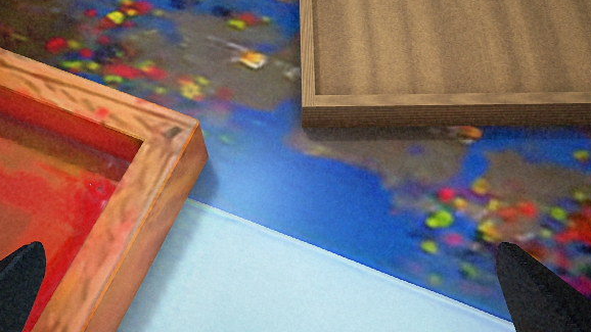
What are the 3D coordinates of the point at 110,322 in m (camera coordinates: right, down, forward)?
(-0.095, 0.080, 0.305)

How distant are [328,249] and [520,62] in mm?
179

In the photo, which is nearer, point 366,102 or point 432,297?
point 432,297

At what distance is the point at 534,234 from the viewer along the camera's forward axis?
342mm

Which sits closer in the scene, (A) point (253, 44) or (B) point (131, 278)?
(B) point (131, 278)

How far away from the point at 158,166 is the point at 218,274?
2.72 inches

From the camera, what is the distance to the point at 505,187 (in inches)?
14.01

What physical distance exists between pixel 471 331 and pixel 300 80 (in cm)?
18.6

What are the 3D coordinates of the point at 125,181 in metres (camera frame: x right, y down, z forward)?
(-0.089, 0.008, 0.310)

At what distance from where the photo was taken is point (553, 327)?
9.0 centimetres

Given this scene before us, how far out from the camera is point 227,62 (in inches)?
15.64

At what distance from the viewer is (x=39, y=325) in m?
0.277

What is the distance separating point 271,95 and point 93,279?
16.3 centimetres

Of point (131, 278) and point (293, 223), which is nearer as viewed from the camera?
point (131, 278)

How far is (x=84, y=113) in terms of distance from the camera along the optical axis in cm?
32.9

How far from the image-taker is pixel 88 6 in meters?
0.419

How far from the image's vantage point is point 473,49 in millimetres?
392

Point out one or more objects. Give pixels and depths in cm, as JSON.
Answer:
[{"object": "wooden tray wall", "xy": [440, 109], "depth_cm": 35.7}]
